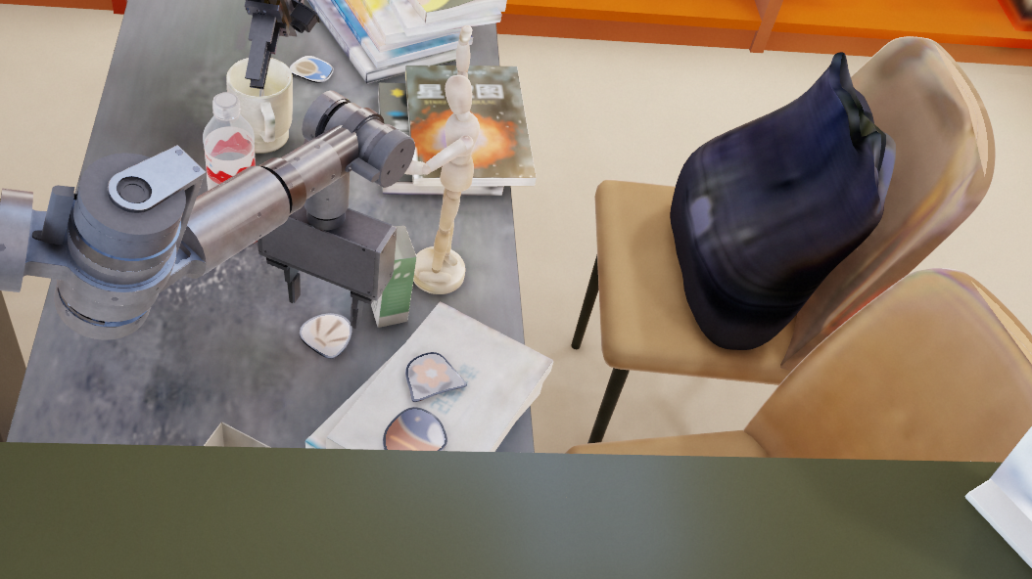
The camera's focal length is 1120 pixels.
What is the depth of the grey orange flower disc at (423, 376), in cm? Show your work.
Physical size ≈ 5.5 cm
Edge pixels: (407, 381), (453, 367)
Size in the image = √((453 - 407)² + (381 - 367)²) = 48 px
Distance from the camera = focal length · physical size / size in the image = 1120 · 5.5 / 48 = 128.3 cm
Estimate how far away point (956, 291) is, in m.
1.38
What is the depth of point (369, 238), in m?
1.20
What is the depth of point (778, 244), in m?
1.65
